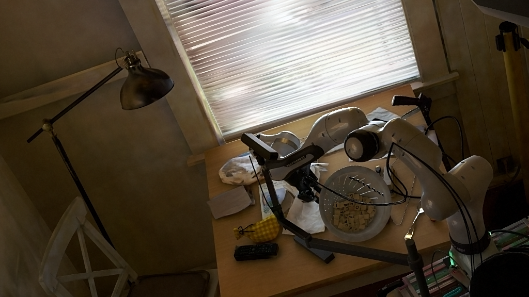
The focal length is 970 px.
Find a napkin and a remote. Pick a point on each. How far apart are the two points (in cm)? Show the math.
Napkin: pixel (231, 198), depth ~ 380.7 cm
Remote: pixel (268, 253), depth ~ 349.8 cm
Difference in the image plane ~ 23.3 cm
Depth difference = 380.7 - 349.8 = 30.9 cm
Total distance = sqrt(difference in the image plane**2 + depth difference**2) = sqrt(23.3**2 + 30.9**2) = 38.7 cm
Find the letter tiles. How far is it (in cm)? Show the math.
Pixel: (342, 219)
Opposite edges: (333, 212), (371, 221)
Apparent size = sqrt((371 - 333)**2 + (221 - 212)**2) = 39 px
True size ~ 14.0 cm
Distance from the camera = focal length * true size / apparent size = 970 * 14.0 / 39 = 348.2 cm
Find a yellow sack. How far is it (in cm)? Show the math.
Pixel: (272, 227)
Opposite edges: (254, 223), (261, 242)
Apparent size = sqrt((261 - 254)**2 + (242 - 223)**2) = 20 px
True size ~ 7.6 cm
Distance from the camera = focal length * true size / apparent size = 970 * 7.6 / 20 = 368.6 cm
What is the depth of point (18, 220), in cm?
399.8
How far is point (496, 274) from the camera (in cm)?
275.6
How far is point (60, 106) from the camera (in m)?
3.927
